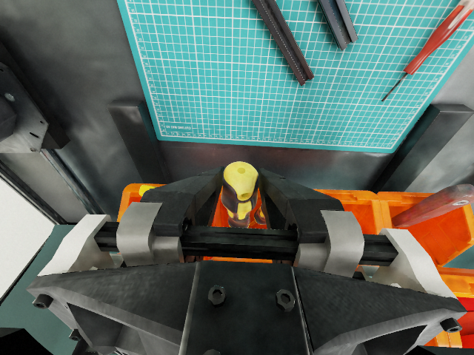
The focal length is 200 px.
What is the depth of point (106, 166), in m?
0.447
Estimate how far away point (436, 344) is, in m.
0.162
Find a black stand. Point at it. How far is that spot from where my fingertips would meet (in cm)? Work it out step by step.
Where the fingertips would meet: pixel (240, 175), depth ≈ 16.7 cm
Black stand: pixel (413, 149), depth ≈ 34.7 cm
Ahead = object depth − fingertip depth = 34.7 − 16.7 = 18.0 cm
Right of the fingertips ≈ 30.3 cm
Down from the fingertips ≈ -4.8 cm
Straight-line distance = √(ahead² + right² + down²) = √(18.0² + 30.3² + (-4.8)²) = 35.6 cm
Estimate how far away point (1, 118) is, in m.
0.294
